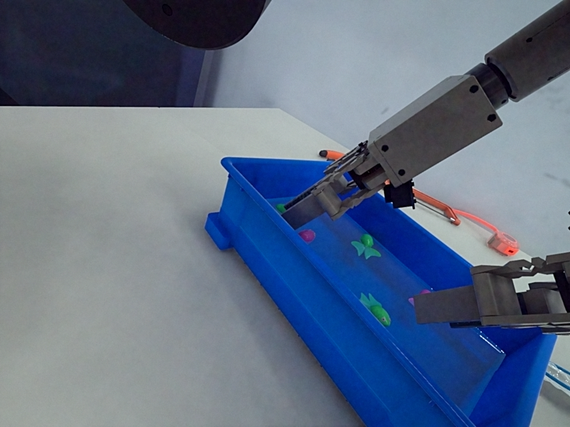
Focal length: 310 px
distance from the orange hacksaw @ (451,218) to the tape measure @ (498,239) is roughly 9 cm
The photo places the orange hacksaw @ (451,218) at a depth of 65 cm.
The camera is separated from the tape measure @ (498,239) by 61 cm.
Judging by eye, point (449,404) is 16 cm from the camera.
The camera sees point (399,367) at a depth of 19 cm.
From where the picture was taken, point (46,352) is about 19 cm away.
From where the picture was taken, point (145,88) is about 120 cm away.
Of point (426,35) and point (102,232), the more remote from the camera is point (426,35).
